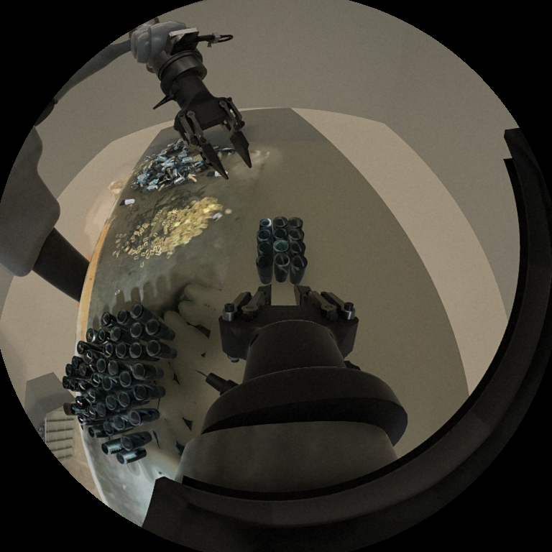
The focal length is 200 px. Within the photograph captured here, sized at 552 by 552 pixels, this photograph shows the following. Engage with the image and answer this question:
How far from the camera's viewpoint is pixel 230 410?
0.038 metres

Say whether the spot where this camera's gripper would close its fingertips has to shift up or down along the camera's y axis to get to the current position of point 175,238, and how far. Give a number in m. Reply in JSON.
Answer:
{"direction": "up", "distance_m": 0.087}

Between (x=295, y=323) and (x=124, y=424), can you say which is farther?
(x=124, y=424)

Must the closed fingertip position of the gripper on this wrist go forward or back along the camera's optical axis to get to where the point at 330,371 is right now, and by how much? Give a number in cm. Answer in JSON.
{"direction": "back", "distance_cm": 19.4}

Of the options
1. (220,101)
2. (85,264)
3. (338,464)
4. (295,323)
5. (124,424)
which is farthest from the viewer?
(85,264)

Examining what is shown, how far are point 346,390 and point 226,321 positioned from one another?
3.65 inches

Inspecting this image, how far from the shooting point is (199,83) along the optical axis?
16.5 cm

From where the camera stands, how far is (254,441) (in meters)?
0.027

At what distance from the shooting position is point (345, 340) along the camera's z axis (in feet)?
0.363

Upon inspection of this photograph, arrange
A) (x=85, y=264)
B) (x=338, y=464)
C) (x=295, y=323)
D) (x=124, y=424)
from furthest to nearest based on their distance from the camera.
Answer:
1. (x=85, y=264)
2. (x=124, y=424)
3. (x=295, y=323)
4. (x=338, y=464)

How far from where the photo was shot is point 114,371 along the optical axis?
0.629ft

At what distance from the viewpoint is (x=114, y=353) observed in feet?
0.652

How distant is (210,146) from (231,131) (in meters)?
0.048

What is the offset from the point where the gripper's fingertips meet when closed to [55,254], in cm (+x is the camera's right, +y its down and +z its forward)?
(-54.6, -6.4, 2.1)

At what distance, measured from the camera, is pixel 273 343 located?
7.8 cm

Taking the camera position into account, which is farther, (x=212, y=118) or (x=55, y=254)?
(x=55, y=254)

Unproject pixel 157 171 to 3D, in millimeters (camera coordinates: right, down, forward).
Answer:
(-360, -316, 461)

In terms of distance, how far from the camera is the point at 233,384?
73 millimetres

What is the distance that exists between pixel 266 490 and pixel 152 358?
0.930 ft

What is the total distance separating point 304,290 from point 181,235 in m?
0.283

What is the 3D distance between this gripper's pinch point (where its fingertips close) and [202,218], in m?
0.245

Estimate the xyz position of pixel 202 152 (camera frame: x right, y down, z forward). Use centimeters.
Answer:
(-10.0, -16.8, 21.6)

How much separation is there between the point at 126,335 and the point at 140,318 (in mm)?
39

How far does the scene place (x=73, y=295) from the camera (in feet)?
1.139

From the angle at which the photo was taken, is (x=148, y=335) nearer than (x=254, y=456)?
No

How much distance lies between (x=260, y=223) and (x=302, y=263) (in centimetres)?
9.1

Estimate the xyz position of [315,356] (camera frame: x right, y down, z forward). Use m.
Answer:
(0.014, 0.029, 0.066)
